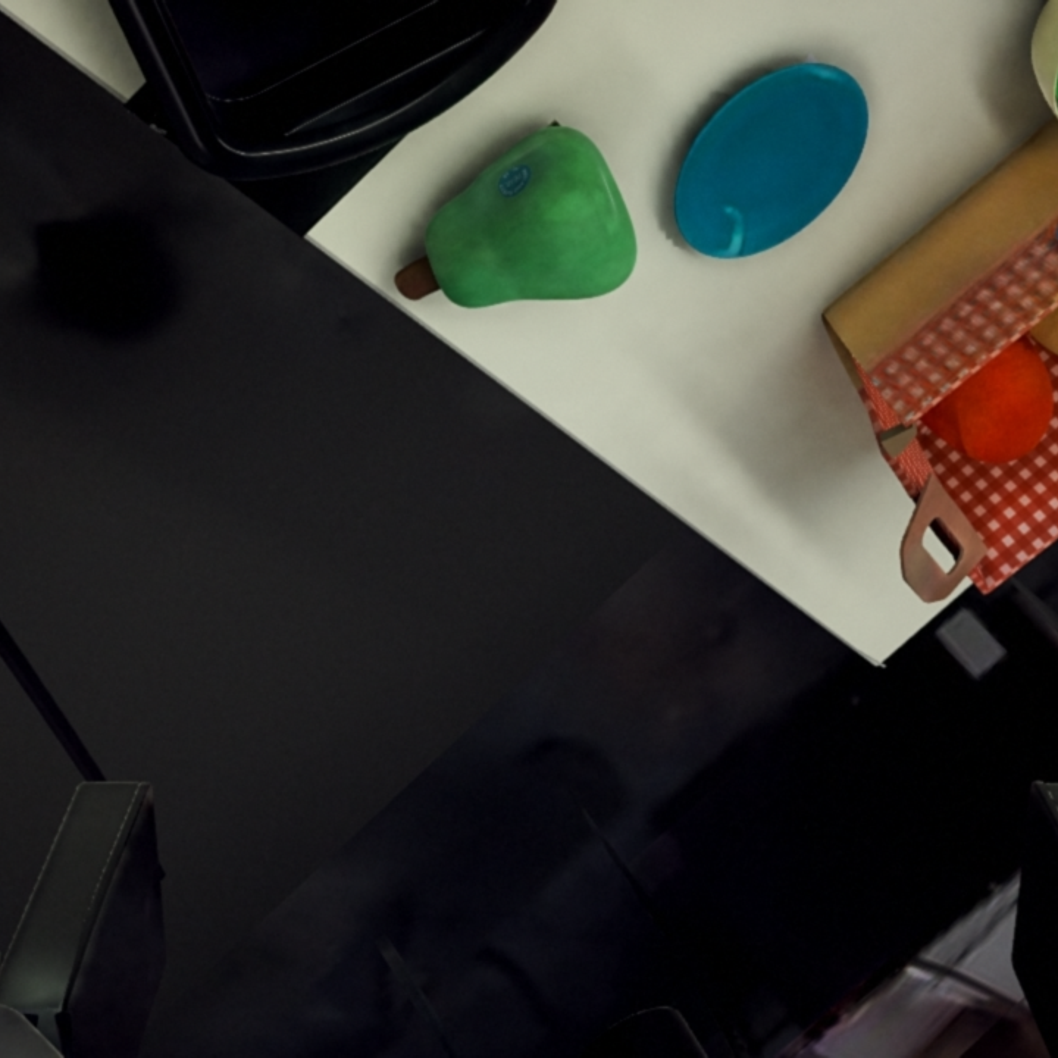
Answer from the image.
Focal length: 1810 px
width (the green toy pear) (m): 0.08
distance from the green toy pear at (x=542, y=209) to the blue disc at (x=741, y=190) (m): 0.15
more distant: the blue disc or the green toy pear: blue disc
